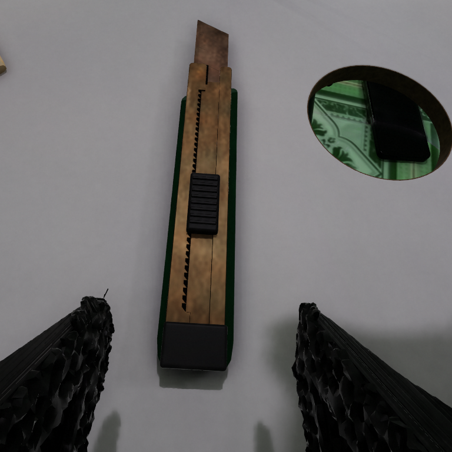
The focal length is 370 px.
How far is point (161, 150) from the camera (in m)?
0.185
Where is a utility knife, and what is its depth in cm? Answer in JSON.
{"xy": [206, 181], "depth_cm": 16.1}
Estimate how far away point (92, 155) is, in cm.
18.1
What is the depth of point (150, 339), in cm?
14.6
